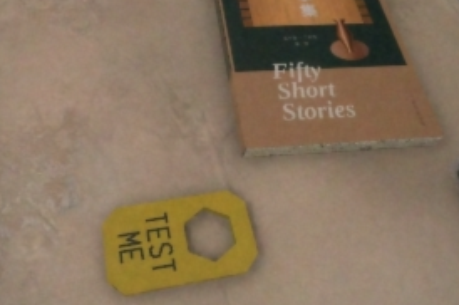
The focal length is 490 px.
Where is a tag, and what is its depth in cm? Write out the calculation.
Position in the image: (153, 248)
Edge pixels: (105, 255), (251, 228)
Size in pixels = √((251 − 105)² + (255 − 228)²) = 148 px
Actual size ≈ 8.7 cm
Distance = focal length × actual size ÷ size in pixels = 490 × 8.7 ÷ 148 = 28.8 cm
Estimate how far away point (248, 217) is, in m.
0.30
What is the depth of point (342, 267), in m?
0.30
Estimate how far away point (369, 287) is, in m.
0.29
